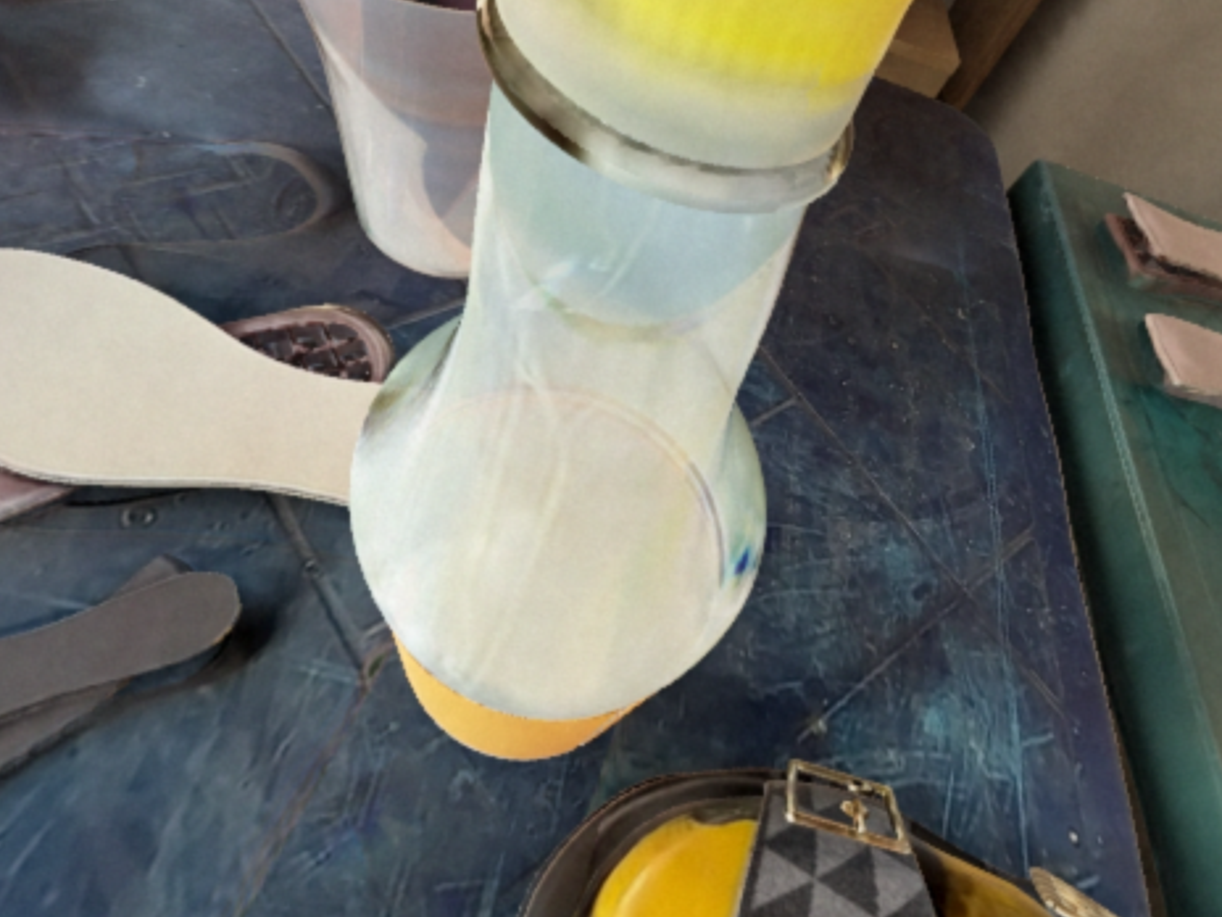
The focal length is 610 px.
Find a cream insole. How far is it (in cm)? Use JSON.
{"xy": [51, 325], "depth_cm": 23.6}
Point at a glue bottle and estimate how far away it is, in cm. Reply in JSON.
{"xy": [491, 462], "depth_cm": 8.9}
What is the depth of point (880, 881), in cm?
16.2
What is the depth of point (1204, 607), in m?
0.350
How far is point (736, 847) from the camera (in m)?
0.174
